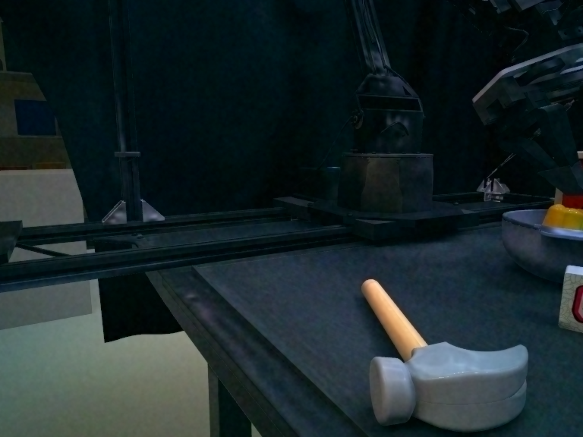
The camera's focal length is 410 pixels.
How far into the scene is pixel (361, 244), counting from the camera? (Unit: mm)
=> 491
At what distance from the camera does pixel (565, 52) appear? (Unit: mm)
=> 331
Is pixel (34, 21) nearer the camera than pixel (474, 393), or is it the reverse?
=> pixel (474, 393)
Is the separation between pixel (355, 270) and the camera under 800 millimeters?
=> yes
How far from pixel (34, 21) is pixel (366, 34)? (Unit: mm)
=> 437
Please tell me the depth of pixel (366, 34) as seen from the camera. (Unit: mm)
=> 589
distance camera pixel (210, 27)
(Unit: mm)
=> 555
